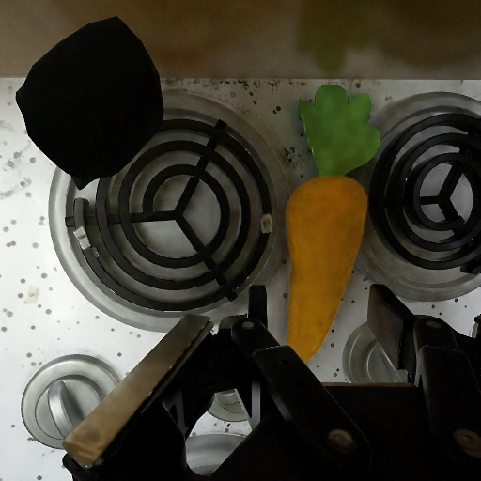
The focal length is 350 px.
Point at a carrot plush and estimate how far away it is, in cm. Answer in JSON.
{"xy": [322, 251], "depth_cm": 17.7}
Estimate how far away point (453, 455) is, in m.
0.066
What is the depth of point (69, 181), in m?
0.178
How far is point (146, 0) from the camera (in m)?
0.124
